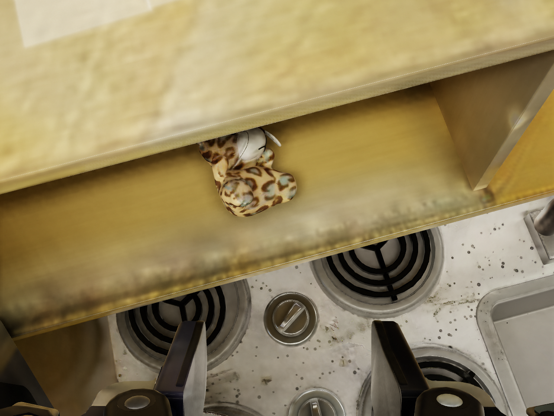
Order the stove knob at (284, 320) and the stuffed toy animal at (250, 186) by distance to the camera: which is closest?
Answer: The stuffed toy animal.
Check whether the distance from the camera to pixel (177, 8) exceeds 50 cm.
Answer: No.
What's the distance to pixel (488, 169) from the camera position in centimeters?
Answer: Around 33.4 cm.
What is the distance between the camera and pixel (481, 277) in centimeters?
Answer: Around 59.0 cm.
For this image, determine the depth of pixel (243, 242). In centimeters, please.
Answer: Around 36.2 cm.
delta depth pixel (219, 211) vs pixel (390, 35) in centimeters?
Answer: Around 17.2 cm.
Camera-to-pixel (72, 193) range in centimeters?
Answer: Around 38.2 cm.
